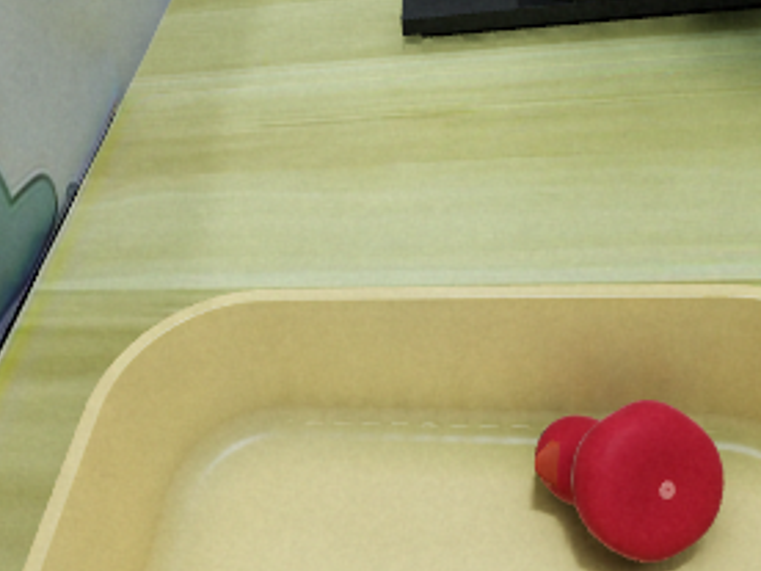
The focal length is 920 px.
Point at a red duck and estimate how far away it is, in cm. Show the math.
Pixel: (660, 484)
Edges: (584, 522), (689, 418)
Size in the image = √((689 − 584)² + (522 − 418)²) = 148 px
Physical size ≈ 4.4 cm
Distance = focal length × physical size / size in the image = 920 × 4.4 / 148 = 27.4 cm
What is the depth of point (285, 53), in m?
0.541
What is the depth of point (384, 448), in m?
0.321
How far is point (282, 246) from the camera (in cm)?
41.3
